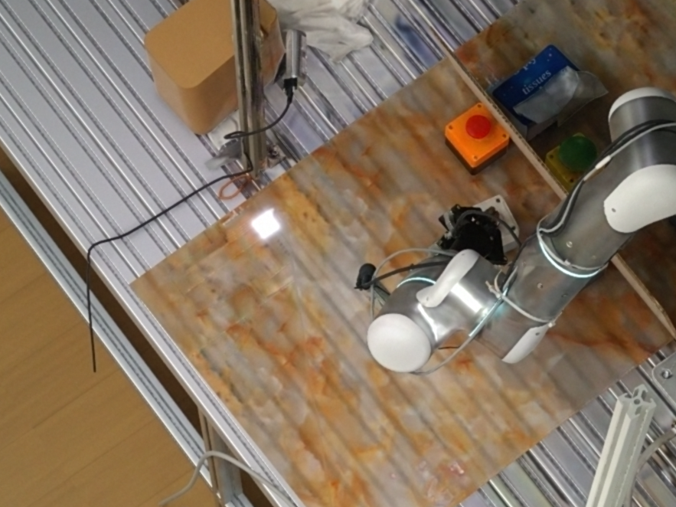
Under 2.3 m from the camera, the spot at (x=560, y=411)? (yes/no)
no

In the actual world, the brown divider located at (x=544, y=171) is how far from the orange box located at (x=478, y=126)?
approx. 0.21 m

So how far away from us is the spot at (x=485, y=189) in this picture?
approx. 4.33 m

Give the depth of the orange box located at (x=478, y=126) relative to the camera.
approx. 4.28 m

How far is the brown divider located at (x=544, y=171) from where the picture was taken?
approx. 4.10 m

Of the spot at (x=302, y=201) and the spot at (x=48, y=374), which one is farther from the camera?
the spot at (x=48, y=374)

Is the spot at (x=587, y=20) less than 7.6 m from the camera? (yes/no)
yes

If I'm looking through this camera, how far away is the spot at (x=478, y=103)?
approx. 4.39 m

